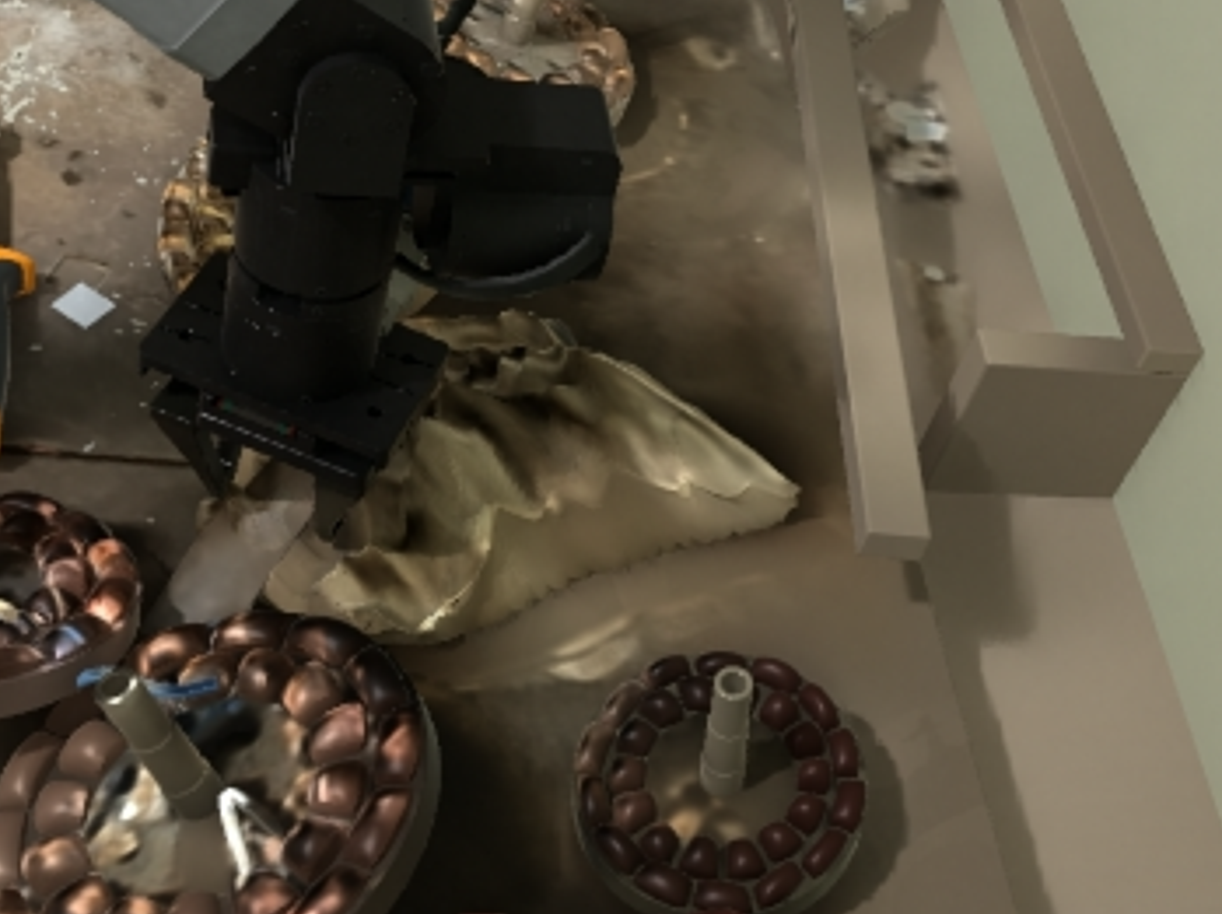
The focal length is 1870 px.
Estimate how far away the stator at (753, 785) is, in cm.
74.4
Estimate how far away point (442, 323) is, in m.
0.85
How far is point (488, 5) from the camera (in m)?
1.04
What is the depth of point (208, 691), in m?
0.68
